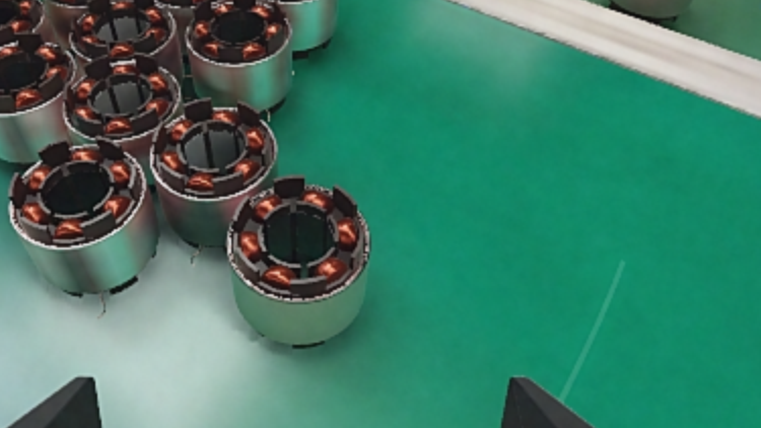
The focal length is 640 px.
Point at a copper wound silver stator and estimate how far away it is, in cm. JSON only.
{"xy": [281, 209], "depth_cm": 20.5}
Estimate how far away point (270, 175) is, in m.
0.220
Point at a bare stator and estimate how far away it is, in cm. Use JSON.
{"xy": [96, 230], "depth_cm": 19.9}
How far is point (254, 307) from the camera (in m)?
0.195
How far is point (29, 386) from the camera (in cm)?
20.5
